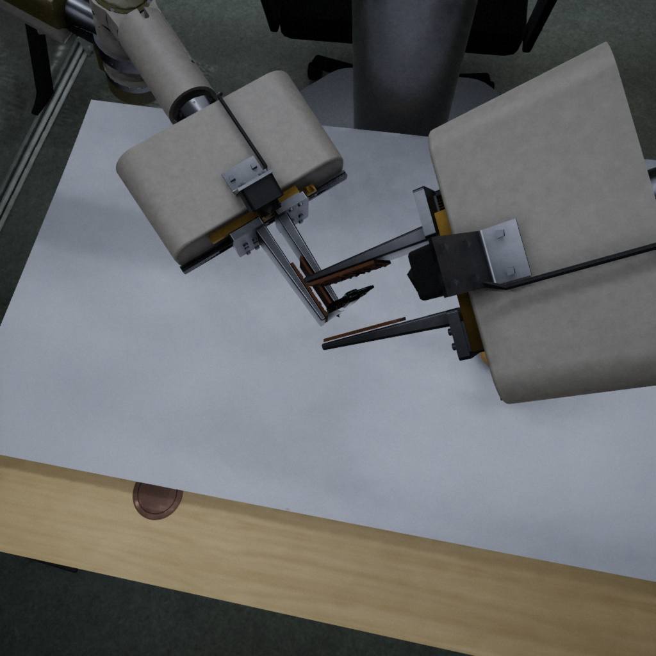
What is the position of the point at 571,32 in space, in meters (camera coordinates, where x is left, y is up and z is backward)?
(-0.811, 0.984, -1.552)

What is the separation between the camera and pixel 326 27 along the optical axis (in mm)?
1081

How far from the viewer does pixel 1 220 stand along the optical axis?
144.2cm

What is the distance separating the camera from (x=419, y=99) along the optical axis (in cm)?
64.6

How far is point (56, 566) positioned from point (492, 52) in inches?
62.63

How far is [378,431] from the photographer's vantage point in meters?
0.513

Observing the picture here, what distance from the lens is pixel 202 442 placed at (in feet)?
1.708

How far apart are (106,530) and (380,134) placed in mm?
597

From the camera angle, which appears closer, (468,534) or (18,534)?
(468,534)

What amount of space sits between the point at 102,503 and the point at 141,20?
480mm

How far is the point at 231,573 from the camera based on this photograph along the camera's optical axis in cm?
49.7

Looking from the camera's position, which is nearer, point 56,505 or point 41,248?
point 56,505

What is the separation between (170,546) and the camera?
0.509 meters

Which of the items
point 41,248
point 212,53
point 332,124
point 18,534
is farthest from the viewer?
point 212,53

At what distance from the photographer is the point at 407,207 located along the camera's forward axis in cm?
59.8

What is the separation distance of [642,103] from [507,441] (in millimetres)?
1479

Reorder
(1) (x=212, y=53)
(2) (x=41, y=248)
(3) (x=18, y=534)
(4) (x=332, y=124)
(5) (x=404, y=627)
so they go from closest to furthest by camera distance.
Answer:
1. (5) (x=404, y=627)
2. (3) (x=18, y=534)
3. (2) (x=41, y=248)
4. (4) (x=332, y=124)
5. (1) (x=212, y=53)

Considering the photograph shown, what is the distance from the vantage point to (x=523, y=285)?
0.698 ft

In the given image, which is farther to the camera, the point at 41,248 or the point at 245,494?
the point at 41,248

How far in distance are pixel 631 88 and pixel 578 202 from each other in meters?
1.676

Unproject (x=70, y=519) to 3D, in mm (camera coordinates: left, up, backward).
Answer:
(291, -216, -524)

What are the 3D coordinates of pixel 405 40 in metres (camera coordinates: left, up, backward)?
(-0.093, 0.346, -0.559)

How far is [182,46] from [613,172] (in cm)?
32.6
